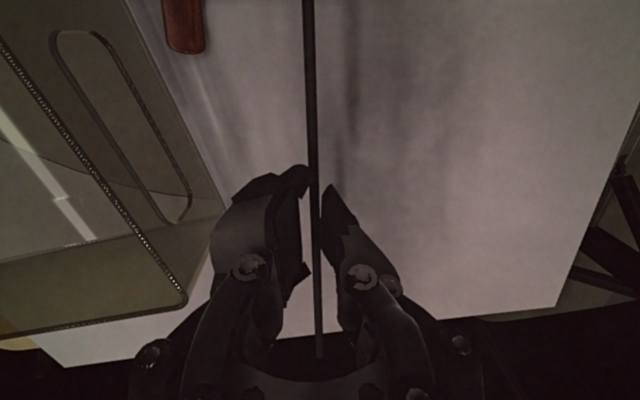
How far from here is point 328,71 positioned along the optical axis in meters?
0.150

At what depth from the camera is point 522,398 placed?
3.542ft

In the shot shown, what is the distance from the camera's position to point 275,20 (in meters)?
0.137

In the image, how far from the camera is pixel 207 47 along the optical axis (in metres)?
0.143

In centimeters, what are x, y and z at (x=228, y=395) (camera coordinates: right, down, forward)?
(-1.9, 4.2, 5.8)

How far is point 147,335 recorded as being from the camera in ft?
0.874

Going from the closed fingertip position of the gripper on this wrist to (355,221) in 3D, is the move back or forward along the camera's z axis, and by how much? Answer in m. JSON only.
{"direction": "back", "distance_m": 0.023}

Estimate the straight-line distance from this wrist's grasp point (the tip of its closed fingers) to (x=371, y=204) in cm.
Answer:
7.5

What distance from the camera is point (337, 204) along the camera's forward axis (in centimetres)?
11.5

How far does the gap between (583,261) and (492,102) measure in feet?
5.054

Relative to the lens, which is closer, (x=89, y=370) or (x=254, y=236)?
(x=254, y=236)

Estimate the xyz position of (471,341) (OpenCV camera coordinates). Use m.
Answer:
(0.042, 0.039, 0.076)

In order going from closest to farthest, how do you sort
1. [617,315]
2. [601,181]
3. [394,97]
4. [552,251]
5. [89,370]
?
1. [394,97]
2. [601,181]
3. [552,251]
4. [89,370]
5. [617,315]

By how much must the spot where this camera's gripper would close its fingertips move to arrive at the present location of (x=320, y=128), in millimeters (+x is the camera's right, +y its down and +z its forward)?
(3, -43, 35)

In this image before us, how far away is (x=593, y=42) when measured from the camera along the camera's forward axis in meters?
0.144

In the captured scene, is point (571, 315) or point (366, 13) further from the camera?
point (571, 315)

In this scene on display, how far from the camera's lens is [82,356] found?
280 mm

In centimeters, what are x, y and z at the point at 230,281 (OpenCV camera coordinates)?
(-2.4, 2.1, 7.1)

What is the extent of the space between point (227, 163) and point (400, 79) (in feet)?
0.382

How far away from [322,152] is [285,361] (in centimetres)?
119.7

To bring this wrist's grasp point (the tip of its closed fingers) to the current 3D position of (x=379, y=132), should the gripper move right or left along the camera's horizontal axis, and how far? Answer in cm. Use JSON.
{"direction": "right", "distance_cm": 3.9}

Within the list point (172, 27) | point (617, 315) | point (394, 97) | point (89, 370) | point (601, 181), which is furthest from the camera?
point (617, 315)

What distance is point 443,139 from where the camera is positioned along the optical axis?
0.171 m

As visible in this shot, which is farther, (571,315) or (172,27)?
(571,315)

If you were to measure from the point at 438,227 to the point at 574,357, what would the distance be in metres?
1.665

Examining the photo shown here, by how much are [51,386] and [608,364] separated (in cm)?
216.6

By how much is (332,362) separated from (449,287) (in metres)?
1.037
